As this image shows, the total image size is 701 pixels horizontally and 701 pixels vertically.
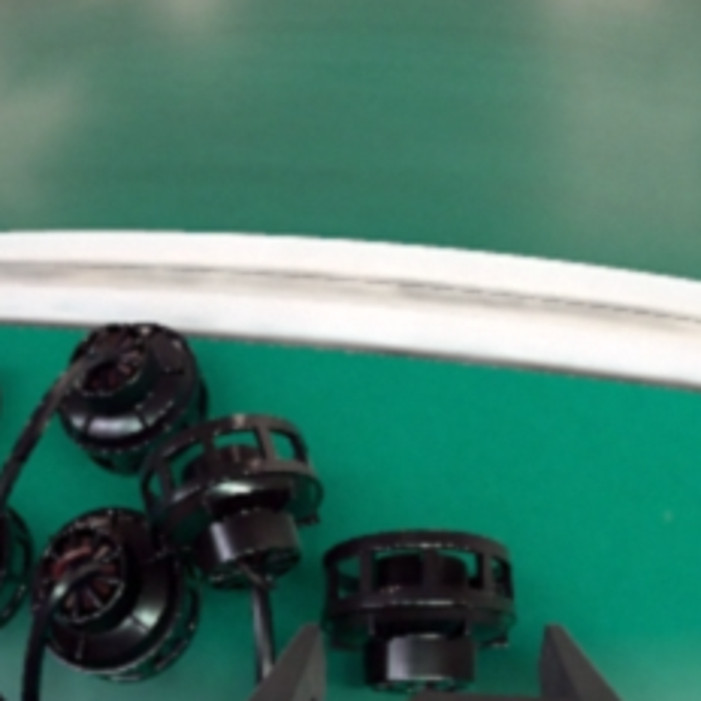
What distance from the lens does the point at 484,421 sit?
0.560 ft

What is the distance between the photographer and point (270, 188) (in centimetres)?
23.4

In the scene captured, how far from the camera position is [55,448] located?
179 millimetres

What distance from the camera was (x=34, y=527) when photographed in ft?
0.543

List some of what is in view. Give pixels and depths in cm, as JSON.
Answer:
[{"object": "black round housing", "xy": [427, 636], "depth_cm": 11.5}]

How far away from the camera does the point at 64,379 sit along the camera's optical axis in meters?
0.141

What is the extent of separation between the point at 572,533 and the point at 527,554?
0.040 feet

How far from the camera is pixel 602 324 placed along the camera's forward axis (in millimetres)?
186

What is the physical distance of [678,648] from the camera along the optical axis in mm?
133

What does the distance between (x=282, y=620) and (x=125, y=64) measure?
0.265 meters

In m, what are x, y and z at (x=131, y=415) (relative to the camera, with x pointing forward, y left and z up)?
(0.161, 0.053, -0.015)

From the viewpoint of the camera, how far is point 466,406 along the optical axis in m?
0.174

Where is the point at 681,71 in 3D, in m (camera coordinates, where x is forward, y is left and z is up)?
(0.266, -0.141, 0.128)
